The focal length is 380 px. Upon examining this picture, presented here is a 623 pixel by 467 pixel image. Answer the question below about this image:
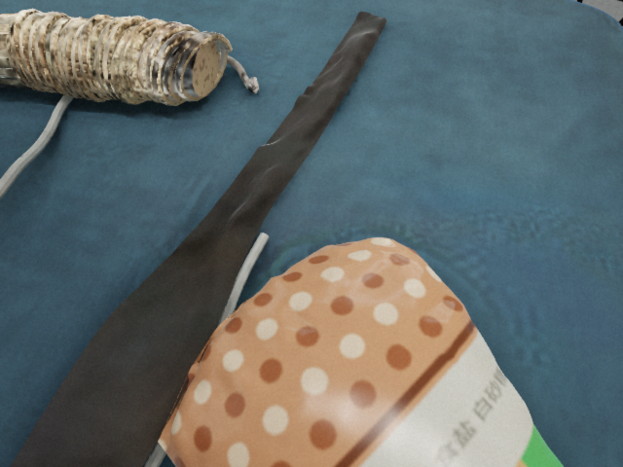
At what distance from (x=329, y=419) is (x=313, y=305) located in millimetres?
33

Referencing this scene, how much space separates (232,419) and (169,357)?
50 millimetres

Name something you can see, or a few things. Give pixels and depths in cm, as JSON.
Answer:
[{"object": "white cord", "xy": [27, 159], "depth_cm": 18.3}, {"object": "black backpack", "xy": [144, 368], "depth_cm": 14.0}]

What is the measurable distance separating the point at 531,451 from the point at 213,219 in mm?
147

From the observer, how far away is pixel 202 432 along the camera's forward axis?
10.8 centimetres

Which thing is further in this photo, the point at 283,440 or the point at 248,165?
the point at 248,165

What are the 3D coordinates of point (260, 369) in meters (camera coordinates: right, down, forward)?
(-0.015, 0.040, 0.110)

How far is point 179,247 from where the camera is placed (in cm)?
16.7

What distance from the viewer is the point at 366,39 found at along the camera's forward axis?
0.877 feet

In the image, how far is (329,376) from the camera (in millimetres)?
103

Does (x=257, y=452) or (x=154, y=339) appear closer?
(x=257, y=452)

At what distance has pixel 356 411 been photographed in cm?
9.7

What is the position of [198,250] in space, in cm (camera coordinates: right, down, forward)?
(-5.2, 0.8, 17.2)

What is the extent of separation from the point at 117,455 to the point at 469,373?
0.115 metres

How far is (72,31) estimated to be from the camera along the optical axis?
198 mm

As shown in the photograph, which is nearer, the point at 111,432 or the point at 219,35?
the point at 111,432

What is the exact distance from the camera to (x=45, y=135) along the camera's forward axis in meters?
0.201

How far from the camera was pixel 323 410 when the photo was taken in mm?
99
